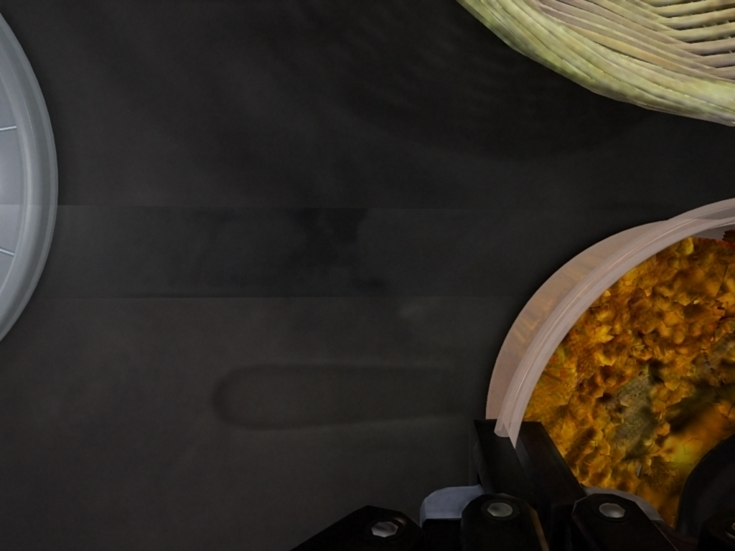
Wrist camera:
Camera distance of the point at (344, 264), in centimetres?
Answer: 18.1
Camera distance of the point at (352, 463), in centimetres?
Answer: 19.1
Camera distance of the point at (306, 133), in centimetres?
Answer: 17.4
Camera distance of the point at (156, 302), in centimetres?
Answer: 17.7
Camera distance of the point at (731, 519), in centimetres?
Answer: 11.5
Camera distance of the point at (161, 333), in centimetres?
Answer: 17.9
